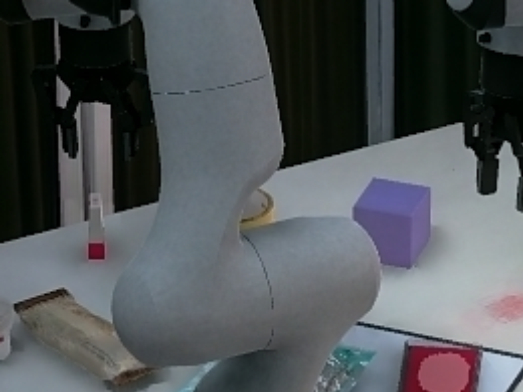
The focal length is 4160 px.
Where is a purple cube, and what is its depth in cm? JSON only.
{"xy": [407, 226], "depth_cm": 448.8}
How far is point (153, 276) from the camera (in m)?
3.708
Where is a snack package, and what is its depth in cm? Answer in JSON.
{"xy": [51, 308], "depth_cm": 436.4}
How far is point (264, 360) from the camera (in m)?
3.813
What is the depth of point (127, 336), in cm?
372.4
